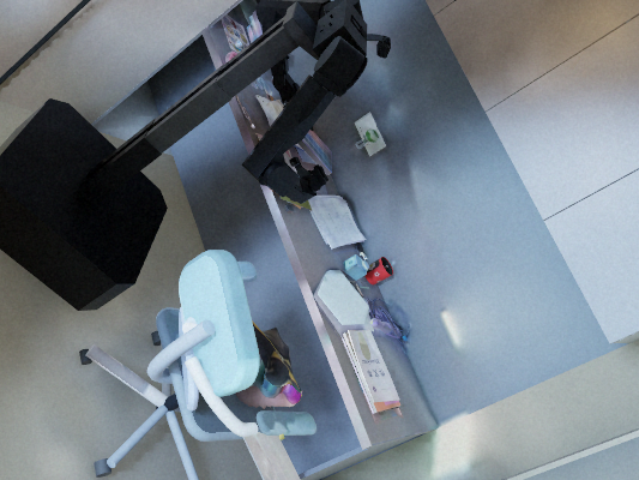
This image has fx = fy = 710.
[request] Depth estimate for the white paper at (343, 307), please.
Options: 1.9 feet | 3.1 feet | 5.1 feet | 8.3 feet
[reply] 8.3 feet
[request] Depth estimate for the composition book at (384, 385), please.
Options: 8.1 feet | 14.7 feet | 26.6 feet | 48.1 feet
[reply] 8.1 feet
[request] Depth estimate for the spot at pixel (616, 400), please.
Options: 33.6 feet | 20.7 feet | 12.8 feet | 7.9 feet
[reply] 7.9 feet
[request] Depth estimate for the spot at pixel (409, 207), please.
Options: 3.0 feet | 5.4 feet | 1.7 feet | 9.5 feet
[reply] 9.5 feet
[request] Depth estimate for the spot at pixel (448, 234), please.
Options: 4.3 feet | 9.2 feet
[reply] 9.2 feet
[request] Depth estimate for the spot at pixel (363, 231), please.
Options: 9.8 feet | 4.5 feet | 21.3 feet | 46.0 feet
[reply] 9.8 feet
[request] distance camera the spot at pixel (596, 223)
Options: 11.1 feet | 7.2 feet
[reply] 7.2 feet
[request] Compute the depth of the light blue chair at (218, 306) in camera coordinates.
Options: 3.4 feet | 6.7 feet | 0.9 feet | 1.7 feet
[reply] 6.7 feet
